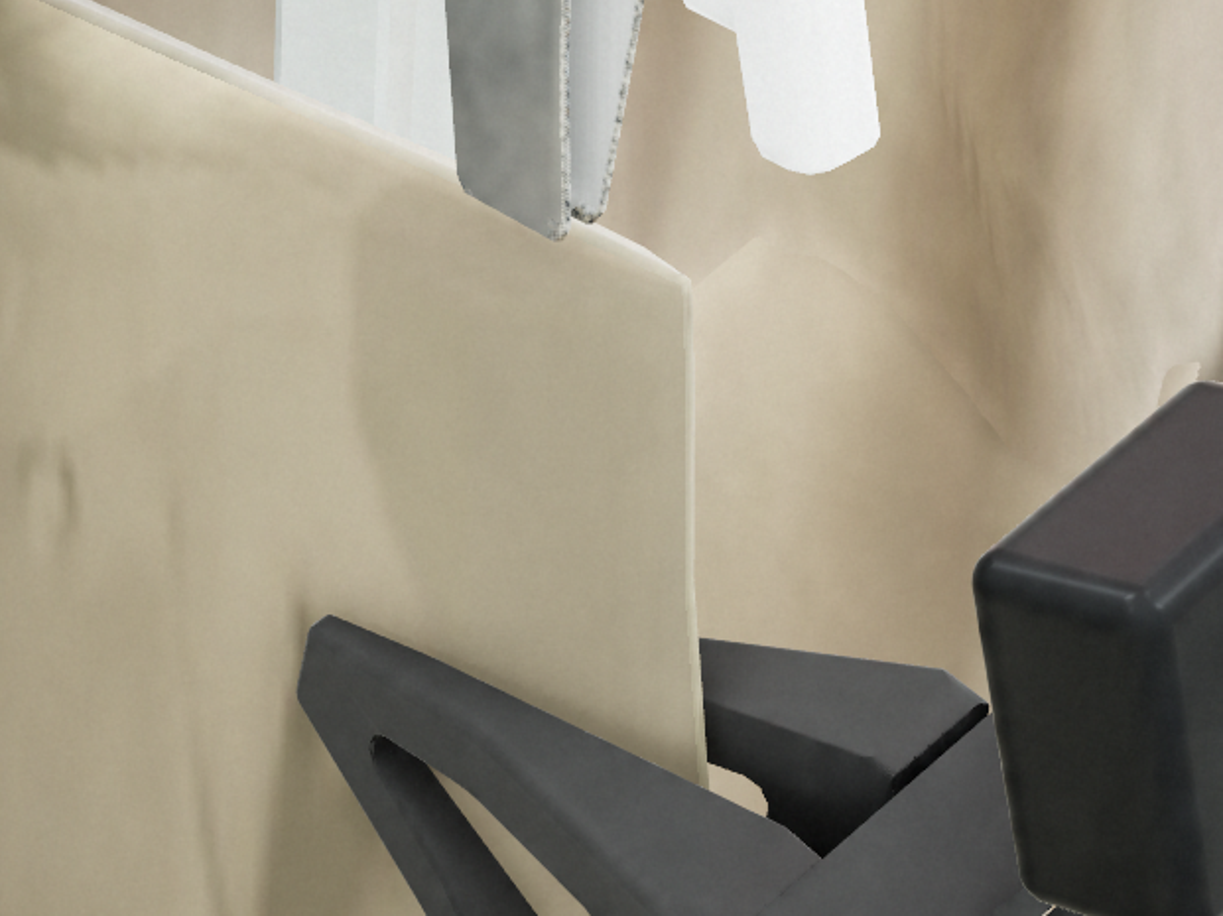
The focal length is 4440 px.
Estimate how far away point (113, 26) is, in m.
0.53
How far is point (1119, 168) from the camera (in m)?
0.95
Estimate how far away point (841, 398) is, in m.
1.02
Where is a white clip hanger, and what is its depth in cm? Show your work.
Position in the image: (542, 97)
Edge pixels: (450, 106), (623, 106)
Size in pixels = 623 - 450 = 173 px
Physical size ~ 1.9 cm
Distance = focal length * physical size / size in pixels = 4440 * 1.9 / 173 = 48.8 cm
